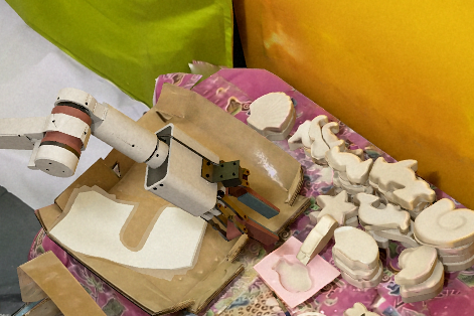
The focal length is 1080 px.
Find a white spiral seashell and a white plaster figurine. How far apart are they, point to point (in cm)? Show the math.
White spiral seashell: at (451, 229), depth ≈ 141.2 cm
White plaster figurine: at (423, 262), depth ≈ 141.4 cm
Offset in the image plane ≈ 5.6 cm
Depth offset = 141.4 - 141.2 = 0.2 cm
Distance = sqrt(offset in the image plane^2 + depth offset^2) = sqrt(5.6^2 + 0.2^2) = 5.6 cm
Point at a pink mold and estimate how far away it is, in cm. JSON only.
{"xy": [283, 278], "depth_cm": 148.9}
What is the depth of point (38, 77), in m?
2.19
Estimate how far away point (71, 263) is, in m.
1.64
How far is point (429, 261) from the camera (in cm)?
141.4
